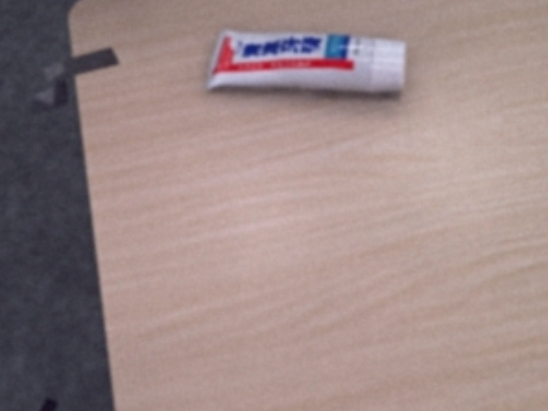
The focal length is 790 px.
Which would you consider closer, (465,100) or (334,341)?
(334,341)

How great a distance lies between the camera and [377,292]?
21.13 inches

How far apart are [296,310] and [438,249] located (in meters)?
0.106

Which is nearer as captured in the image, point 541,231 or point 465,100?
point 541,231

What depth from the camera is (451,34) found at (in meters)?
0.670

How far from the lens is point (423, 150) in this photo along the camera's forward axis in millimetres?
603

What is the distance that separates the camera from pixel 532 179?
587 millimetres

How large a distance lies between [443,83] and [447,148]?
0.065 metres

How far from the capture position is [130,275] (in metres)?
0.543

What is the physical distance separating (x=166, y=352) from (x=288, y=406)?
3.31 inches

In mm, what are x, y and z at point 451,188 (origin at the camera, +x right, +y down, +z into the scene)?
(123, -12, 583)

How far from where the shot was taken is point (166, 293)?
0.535 meters

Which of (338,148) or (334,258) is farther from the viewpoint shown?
(338,148)

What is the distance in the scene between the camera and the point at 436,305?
0.532 m

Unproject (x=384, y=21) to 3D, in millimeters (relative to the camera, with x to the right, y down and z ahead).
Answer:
(92, -157, 680)

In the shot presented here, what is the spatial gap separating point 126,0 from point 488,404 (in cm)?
45.1

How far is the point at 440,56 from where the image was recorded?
0.656 meters
